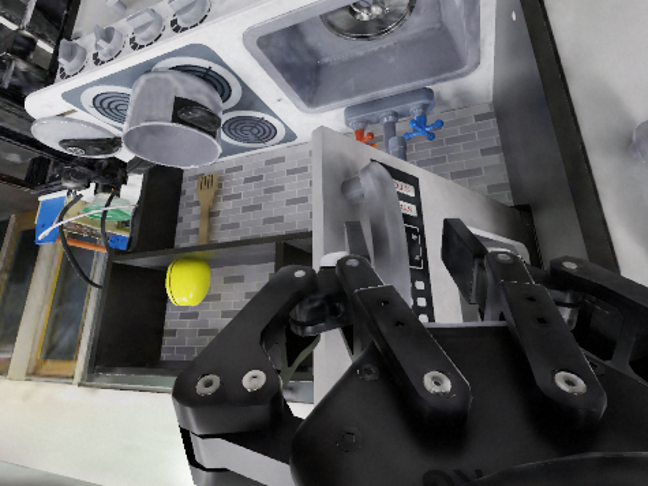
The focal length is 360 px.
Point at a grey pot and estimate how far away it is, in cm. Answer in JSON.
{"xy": [164, 130], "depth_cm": 53.9}
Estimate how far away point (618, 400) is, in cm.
7.4
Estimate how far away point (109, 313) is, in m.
0.56
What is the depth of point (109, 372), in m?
0.51
